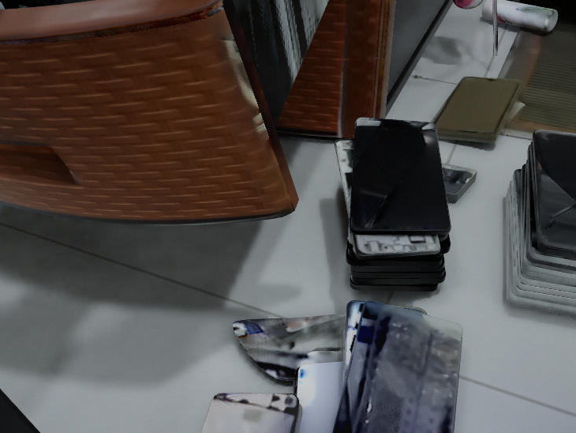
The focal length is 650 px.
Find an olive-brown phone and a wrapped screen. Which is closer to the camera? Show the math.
Olive-brown phone: pixel (485, 110), depth ≈ 84.2 cm
Wrapped screen: pixel (391, 344), depth ≈ 54.7 cm
Compare the depths: 54.7 < 84.2
Answer: wrapped screen
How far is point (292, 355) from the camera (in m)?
0.587
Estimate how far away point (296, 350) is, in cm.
59.1
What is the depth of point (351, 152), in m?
0.681
